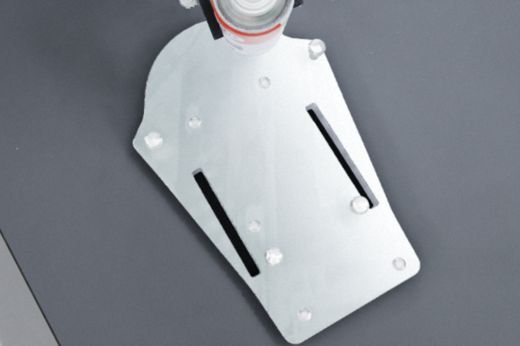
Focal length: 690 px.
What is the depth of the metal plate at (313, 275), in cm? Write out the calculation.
Real size ~ 27.6 cm
Edge pixels: (189, 28), (357, 309)
Size in the image = sqrt((357 - 189)**2 + (309 - 28)**2) = 327 px
Depth = focal length * real size / size in the image = 690 * 27.6 / 327 = 58.2 cm
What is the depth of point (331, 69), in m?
0.595
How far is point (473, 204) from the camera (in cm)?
58.0
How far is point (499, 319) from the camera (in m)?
0.557
